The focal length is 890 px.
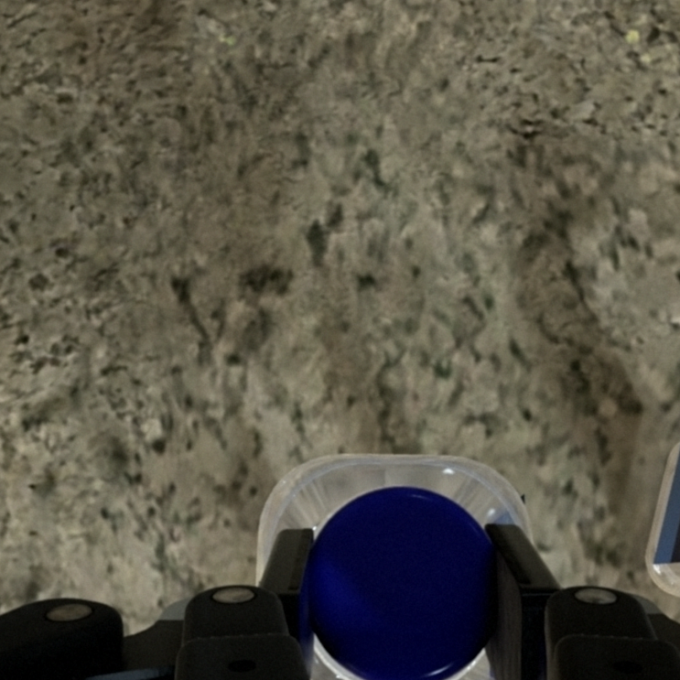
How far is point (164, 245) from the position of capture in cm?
35.1

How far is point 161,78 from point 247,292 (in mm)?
100

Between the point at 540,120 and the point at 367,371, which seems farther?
the point at 540,120

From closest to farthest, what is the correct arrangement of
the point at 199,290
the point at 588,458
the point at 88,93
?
the point at 588,458, the point at 199,290, the point at 88,93

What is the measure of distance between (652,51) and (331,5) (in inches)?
5.25

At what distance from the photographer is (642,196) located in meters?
0.35

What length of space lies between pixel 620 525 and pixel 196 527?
0.15 m

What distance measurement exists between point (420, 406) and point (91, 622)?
23.9cm

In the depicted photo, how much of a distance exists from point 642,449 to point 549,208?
100 mm

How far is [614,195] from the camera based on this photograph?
350 mm

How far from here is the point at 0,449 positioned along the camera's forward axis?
332 millimetres

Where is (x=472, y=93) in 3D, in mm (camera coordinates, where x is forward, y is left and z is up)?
(364, -54, 100)

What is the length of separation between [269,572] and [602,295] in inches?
9.71

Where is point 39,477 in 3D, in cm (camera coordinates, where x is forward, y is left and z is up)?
(32.9, 11.1, -5.1)

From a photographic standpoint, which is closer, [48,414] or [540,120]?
[48,414]

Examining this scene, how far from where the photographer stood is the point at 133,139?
364mm

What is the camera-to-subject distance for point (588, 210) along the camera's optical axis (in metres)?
0.35

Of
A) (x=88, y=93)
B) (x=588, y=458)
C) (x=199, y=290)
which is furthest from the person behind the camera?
(x=88, y=93)

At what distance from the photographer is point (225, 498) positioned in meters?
0.32

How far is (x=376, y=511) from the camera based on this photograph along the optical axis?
0.453 ft

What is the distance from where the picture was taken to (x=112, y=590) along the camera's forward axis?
0.32 metres

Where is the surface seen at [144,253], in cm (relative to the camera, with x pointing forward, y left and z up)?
(35.1, 7.7, 3.3)
